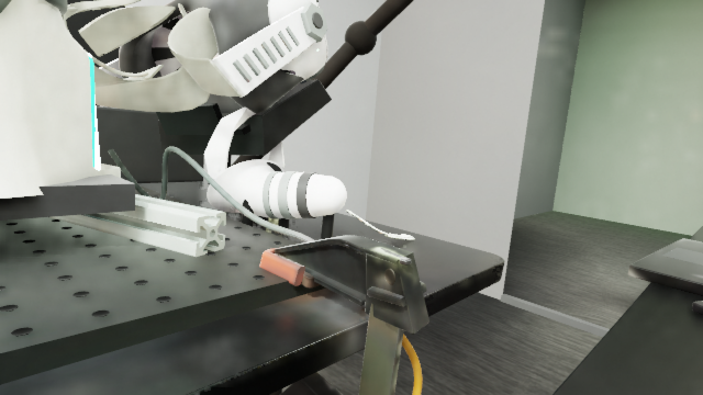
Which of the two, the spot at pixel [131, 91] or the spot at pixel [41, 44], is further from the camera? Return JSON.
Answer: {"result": "spot at pixel [131, 91]"}
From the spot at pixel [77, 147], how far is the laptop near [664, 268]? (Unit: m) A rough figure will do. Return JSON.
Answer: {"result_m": 0.69}
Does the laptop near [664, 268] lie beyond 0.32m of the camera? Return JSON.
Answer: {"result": true}
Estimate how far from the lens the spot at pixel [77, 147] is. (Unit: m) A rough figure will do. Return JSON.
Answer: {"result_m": 0.25}
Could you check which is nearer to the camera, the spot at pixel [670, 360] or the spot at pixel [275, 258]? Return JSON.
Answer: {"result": "spot at pixel [275, 258]"}
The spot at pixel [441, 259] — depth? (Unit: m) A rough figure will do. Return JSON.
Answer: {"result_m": 0.32}
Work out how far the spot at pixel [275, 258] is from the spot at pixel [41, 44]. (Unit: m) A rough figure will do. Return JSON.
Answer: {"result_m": 0.17}
